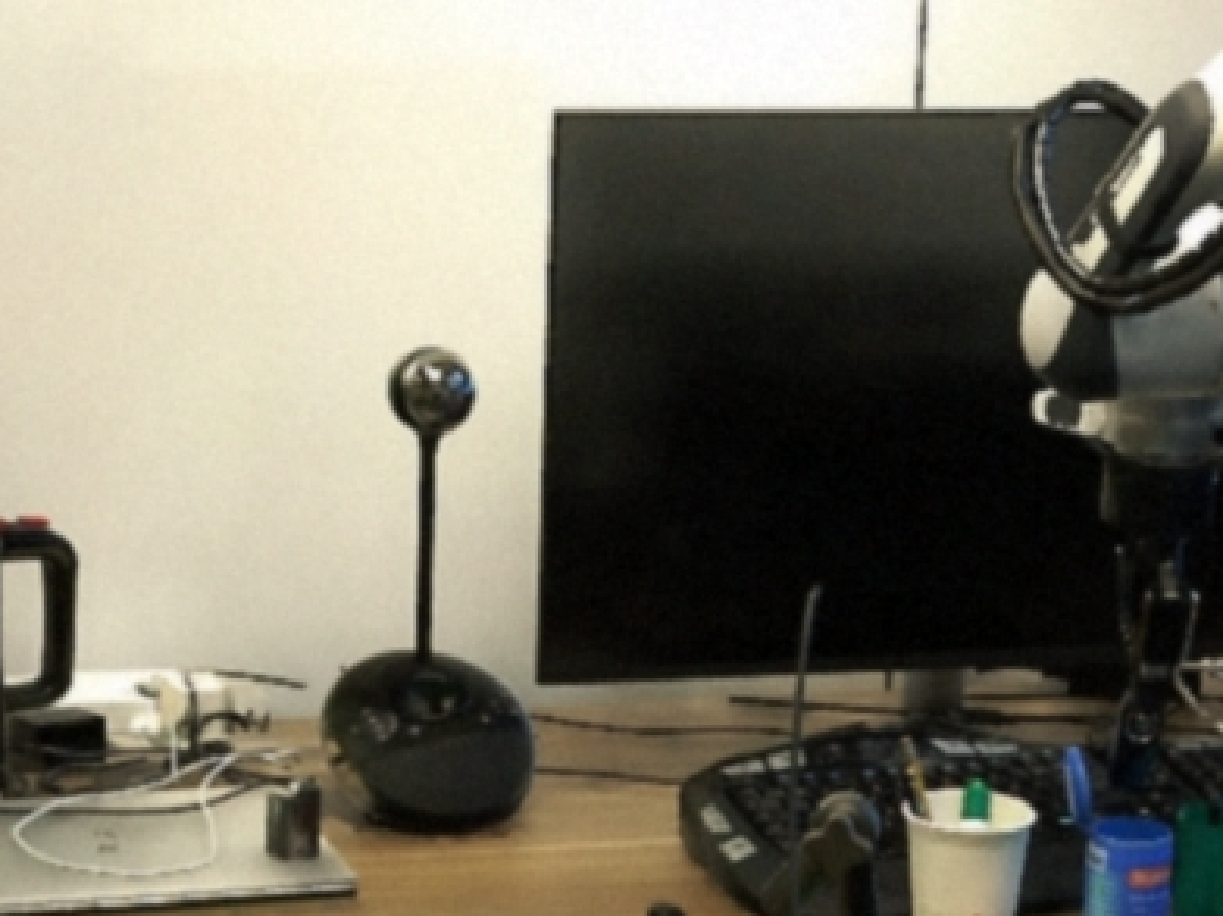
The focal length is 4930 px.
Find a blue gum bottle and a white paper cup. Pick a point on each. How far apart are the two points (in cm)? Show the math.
Blue gum bottle: at (1124, 901), depth ≈ 328.0 cm
White paper cup: at (958, 873), depth ≈ 323.9 cm
Difference across the image ≈ 11.4 cm
Depth difference = 328.0 − 323.9 = 4.1 cm
Straight-line distance = √(difference across the image² + depth difference²) = √(11.4² + 4.1²) = 12.1 cm
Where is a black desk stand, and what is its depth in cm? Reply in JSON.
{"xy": [414, 758], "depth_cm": 348.2}
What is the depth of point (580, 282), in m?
3.535
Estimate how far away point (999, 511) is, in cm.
365.6
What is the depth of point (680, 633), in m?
3.597
